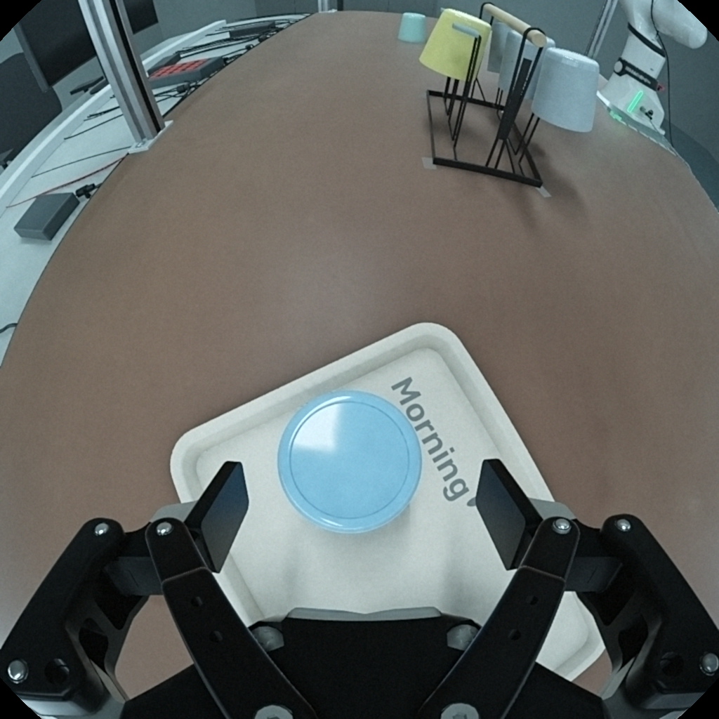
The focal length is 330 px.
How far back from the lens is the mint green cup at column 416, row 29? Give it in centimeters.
Approx. 53.7 cm.
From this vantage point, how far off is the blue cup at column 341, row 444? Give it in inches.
Approx. 4.9 in.
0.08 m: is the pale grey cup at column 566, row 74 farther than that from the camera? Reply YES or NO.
YES.
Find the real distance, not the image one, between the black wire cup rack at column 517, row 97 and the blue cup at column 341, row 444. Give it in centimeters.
Approx. 34.1 cm.
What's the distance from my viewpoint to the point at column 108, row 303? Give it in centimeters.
Approx. 24.6 cm.
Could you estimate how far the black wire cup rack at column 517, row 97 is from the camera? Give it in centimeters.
Approx. 22.3 cm.
